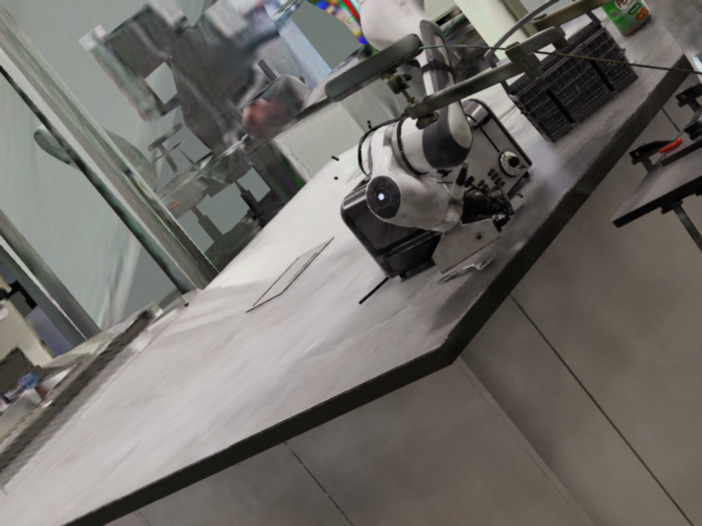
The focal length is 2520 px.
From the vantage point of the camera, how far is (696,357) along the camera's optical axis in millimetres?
5010

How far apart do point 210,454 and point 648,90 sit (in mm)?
1050

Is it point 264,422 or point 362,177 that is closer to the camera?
point 264,422

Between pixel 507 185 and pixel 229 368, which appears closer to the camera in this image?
pixel 507 185

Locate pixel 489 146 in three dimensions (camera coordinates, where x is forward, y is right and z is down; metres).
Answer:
(4.664, 0.257, -0.215)

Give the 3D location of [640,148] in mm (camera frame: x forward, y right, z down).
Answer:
(4420, 509, -202)

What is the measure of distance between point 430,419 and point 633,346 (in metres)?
0.45

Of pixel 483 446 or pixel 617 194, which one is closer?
pixel 483 446

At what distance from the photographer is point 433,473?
190.01 inches

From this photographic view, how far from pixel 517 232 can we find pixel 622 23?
970 millimetres

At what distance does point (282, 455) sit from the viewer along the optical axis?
16.504ft

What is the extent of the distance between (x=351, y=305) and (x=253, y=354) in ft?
1.10

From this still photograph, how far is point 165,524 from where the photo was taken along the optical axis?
211.25 inches

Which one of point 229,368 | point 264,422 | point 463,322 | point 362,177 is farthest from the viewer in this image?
point 362,177

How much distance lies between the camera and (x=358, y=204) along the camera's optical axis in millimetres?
4643

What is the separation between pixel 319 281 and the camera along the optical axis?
5260mm

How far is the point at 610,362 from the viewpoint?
4849mm

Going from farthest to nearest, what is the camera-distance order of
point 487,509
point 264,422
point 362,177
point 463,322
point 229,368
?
point 362,177
point 229,368
point 487,509
point 264,422
point 463,322

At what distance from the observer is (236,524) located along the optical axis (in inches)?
206.24

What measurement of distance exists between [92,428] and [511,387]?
1.30 metres

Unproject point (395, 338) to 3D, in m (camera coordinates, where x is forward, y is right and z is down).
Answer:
(4.342, 0.076, 0.131)

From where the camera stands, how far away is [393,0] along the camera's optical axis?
166.69 inches

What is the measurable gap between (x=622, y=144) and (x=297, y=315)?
88.5cm
